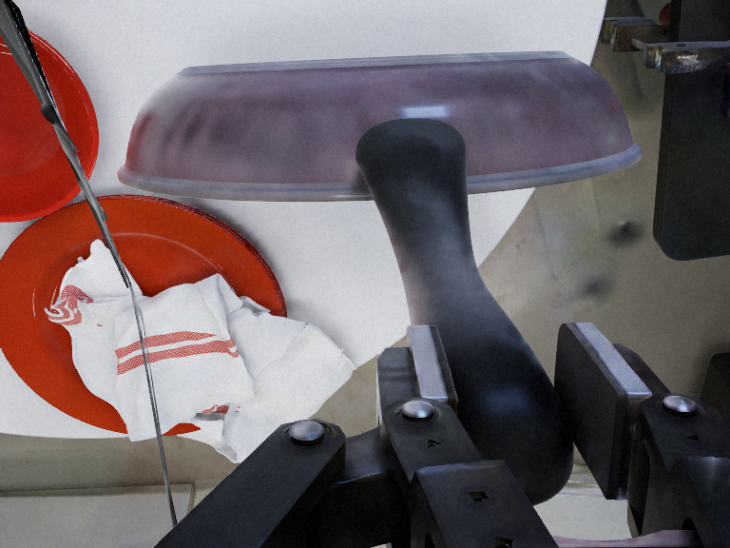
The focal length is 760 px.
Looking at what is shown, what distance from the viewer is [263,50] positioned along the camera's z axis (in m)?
0.588

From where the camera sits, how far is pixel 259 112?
0.343 meters

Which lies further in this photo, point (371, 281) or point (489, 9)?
point (371, 281)

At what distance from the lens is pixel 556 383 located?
17.1 centimetres

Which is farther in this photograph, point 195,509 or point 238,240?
point 238,240

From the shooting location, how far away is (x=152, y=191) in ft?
1.224

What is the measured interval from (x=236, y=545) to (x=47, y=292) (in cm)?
63.6

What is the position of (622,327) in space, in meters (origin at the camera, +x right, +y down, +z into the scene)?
(0.568, 0.119, 1.674)

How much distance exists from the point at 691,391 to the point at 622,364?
181.0cm

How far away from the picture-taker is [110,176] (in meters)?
0.636

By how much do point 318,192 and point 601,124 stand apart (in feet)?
0.495

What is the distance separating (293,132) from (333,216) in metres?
0.331

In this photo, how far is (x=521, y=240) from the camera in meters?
1.542

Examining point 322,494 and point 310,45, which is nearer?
point 322,494

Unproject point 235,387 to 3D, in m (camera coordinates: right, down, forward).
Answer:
(-0.117, 0.102, 0.682)

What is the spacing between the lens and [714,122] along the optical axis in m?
0.612

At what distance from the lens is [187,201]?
65.1 cm
